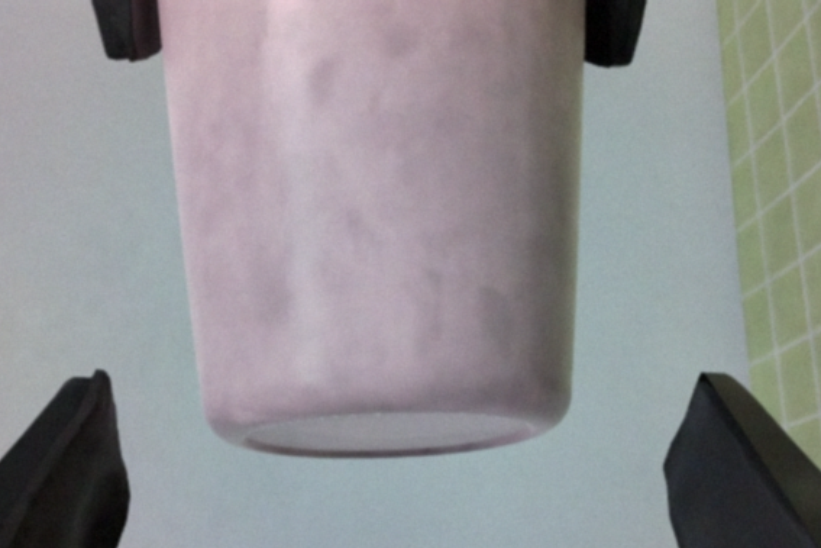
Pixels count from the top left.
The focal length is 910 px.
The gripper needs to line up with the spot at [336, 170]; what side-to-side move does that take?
Left 7 millimeters
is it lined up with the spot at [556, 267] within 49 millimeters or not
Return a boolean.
True
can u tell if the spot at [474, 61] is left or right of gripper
Right
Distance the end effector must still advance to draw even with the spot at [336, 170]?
Approx. 9 millimeters
